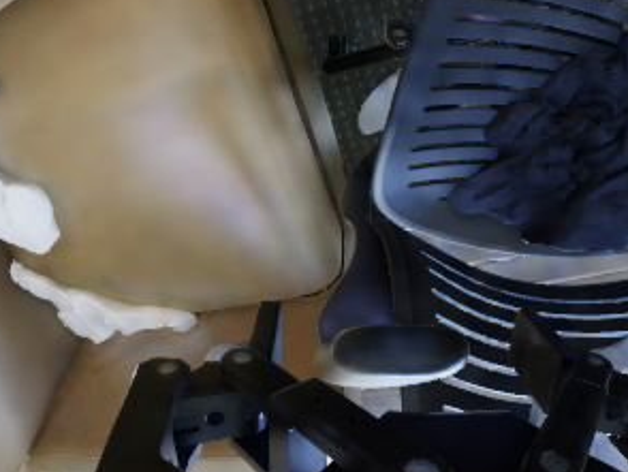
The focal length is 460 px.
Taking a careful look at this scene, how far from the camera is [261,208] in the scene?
0.570 metres

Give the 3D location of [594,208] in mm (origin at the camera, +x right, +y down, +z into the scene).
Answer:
(308, -38, 444)

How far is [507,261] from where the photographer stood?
2.629 ft

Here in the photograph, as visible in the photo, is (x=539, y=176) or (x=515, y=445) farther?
(x=539, y=176)

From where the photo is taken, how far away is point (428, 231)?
55.6 cm

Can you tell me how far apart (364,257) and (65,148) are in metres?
0.378

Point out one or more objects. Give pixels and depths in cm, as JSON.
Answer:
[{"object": "white cloth", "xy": [92, 312], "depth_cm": 70.9}, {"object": "black office chair", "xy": [374, 291], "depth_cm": 36.8}, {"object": "dark cloth", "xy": [616, 122], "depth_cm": 40.8}]

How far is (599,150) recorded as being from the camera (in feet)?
1.406

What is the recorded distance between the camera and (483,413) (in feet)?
0.312

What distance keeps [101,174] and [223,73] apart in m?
0.200

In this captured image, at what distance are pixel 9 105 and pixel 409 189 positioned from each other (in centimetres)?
48.5

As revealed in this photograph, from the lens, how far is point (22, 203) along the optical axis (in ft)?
1.633

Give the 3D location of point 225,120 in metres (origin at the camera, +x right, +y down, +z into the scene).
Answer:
(-0.096, -0.126, 0.485)

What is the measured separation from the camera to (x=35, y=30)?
401 millimetres

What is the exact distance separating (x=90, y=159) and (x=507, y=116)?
1.560ft

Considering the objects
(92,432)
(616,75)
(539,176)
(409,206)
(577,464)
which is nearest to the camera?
(577,464)

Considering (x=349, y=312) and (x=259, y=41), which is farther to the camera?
(x=259, y=41)

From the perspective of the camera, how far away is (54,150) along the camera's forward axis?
1.631ft
